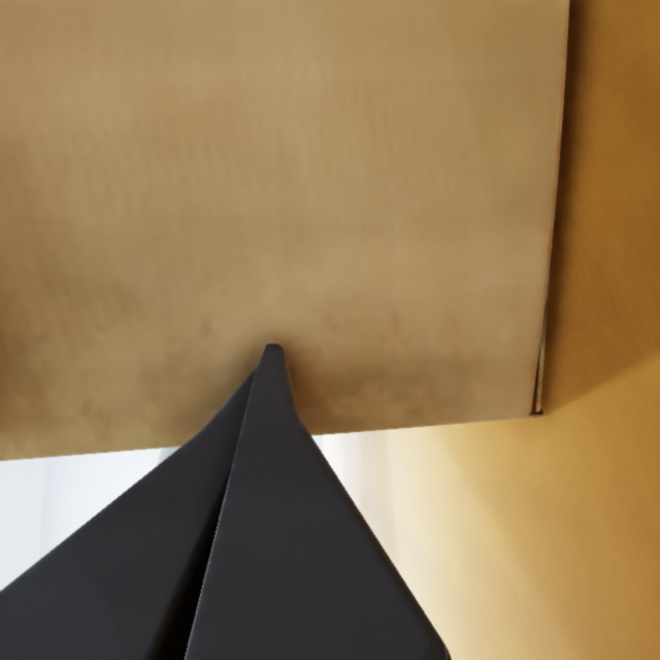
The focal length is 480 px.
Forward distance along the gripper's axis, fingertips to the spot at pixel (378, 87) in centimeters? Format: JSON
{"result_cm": 2.3}
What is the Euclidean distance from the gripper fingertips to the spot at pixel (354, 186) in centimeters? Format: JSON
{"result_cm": 4.4}
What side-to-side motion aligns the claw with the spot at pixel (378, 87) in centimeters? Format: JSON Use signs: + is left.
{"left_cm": -2.2}
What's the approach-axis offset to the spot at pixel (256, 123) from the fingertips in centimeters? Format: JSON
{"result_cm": 1.8}
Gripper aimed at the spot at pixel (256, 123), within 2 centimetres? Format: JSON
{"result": false}
